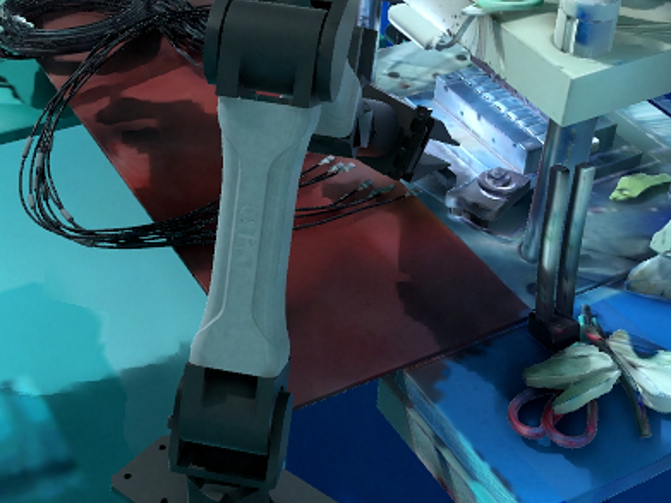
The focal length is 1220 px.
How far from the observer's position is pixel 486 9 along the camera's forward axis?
3.663 feet

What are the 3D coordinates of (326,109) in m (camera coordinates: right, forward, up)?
(-0.007, 1.015, 0.118)

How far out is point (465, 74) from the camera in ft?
4.646

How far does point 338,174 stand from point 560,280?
312mm

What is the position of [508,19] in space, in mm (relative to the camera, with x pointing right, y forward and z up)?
(160, 1126, 213)

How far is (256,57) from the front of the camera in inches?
32.61

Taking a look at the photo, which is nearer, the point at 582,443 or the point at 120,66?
the point at 582,443

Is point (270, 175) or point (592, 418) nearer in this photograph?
point (270, 175)

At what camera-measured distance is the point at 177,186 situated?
4.265 feet

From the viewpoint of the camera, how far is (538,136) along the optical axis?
1321 mm

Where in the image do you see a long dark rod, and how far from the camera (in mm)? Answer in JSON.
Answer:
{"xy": [625, 376], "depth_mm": 1074}

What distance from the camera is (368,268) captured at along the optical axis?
47.53 inches

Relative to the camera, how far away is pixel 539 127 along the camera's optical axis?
1.334 meters

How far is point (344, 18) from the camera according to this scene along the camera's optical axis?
840 millimetres

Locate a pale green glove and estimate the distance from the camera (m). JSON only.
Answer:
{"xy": [579, 376], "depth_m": 1.060}

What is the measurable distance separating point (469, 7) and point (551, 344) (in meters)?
0.317

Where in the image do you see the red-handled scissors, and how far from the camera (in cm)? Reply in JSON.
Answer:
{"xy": [519, 426], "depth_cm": 103.8}

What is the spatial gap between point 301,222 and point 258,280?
40.3cm

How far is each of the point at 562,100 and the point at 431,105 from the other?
1.206ft

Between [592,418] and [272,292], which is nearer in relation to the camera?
[272,292]
